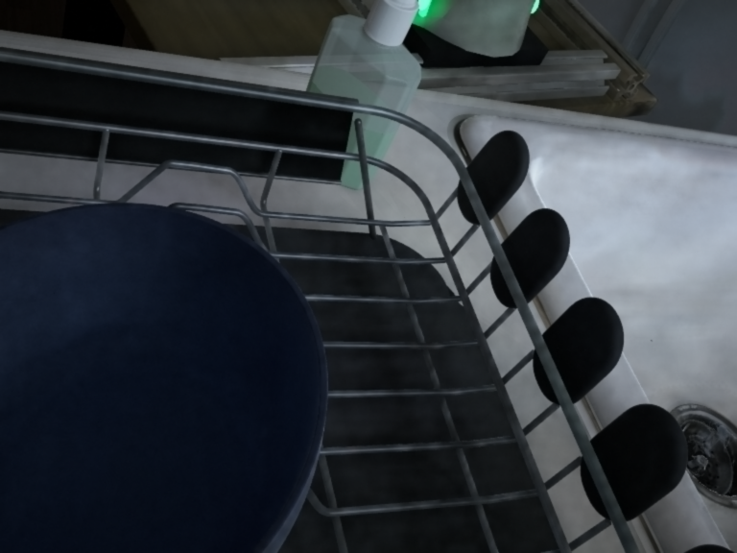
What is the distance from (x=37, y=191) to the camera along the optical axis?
0.497 meters

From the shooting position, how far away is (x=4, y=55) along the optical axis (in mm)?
381

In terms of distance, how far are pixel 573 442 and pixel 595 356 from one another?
147 millimetres

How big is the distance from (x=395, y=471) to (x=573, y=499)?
4.90 inches

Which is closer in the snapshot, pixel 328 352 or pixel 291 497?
pixel 291 497

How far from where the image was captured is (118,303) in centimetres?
34.7

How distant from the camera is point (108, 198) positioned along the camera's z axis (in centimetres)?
51.4

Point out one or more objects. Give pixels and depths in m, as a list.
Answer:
- dish rack (390, 399): 0.458 m

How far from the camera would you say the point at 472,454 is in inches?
17.88

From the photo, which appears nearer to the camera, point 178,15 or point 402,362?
point 402,362

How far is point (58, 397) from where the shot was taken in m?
0.341

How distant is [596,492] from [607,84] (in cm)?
74.8

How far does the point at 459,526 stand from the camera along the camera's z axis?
420mm

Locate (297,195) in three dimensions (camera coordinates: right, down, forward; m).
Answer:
(-0.049, -0.056, 0.577)

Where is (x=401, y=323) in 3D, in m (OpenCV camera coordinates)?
(0.020, 0.028, 0.500)

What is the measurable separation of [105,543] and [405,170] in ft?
1.312

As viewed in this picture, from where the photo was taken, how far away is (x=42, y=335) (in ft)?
1.123

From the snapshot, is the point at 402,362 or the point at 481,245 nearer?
the point at 402,362
